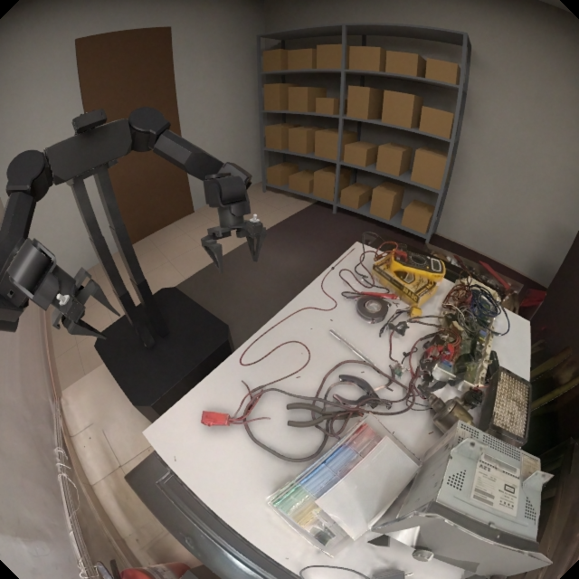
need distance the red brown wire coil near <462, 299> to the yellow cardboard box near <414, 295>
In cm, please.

about 12.3 centimeters

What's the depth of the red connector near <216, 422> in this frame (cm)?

about 39.9 centimeters

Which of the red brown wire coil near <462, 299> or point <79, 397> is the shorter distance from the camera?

the red brown wire coil near <462, 299>

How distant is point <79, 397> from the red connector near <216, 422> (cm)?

about 142.3 centimeters

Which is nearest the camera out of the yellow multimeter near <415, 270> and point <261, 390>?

point <261, 390>

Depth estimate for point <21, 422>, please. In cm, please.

about 61.7 centimeters

